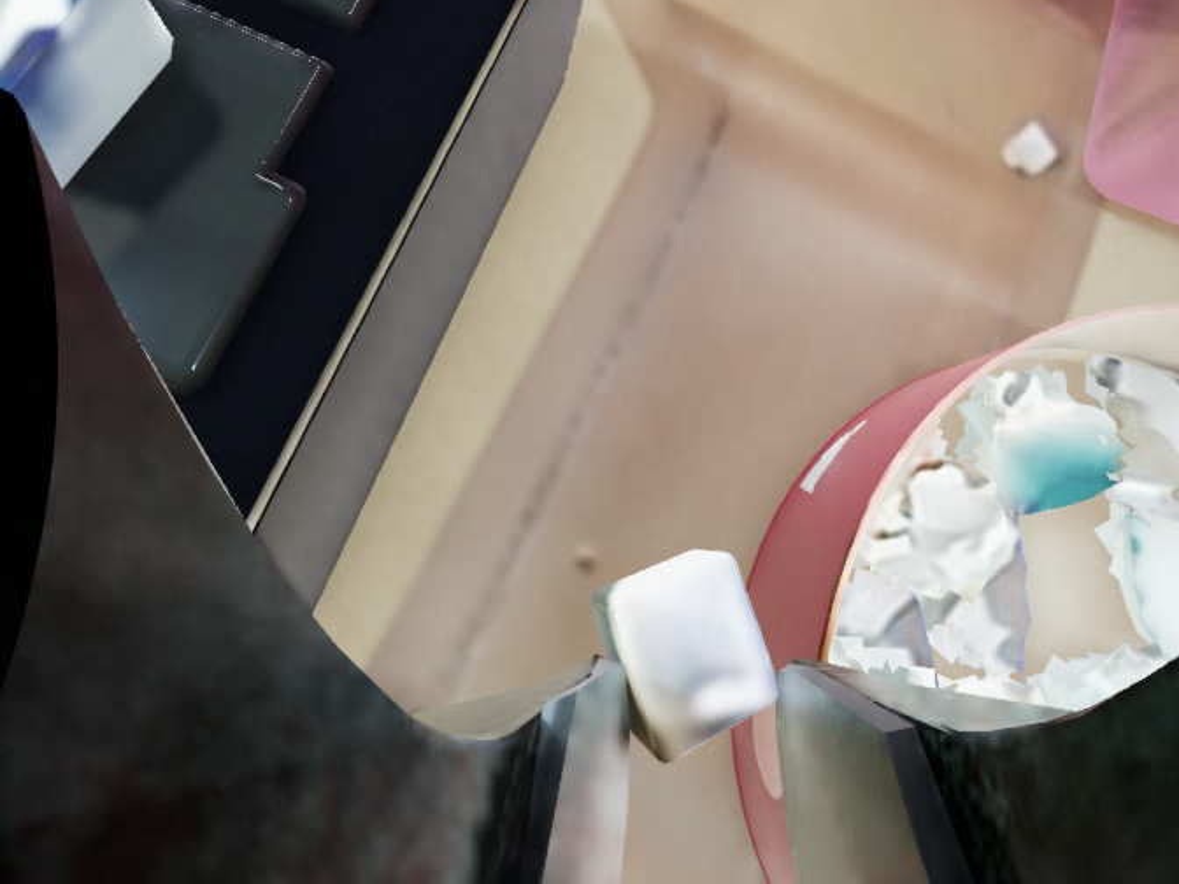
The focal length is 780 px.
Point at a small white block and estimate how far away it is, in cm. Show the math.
Pixel: (657, 616)
Edges: (654, 564), (715, 736)
Apparent size = sqrt((715 - 654)^2 + (736 - 564)^2) = 182 px
Physical size: about 2.4 cm
Depth = focal length * physical size / apparent size = 780 * 2.4 / 182 = 10.3 cm
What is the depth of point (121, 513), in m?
0.016
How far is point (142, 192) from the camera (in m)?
0.145
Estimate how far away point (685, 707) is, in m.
0.102
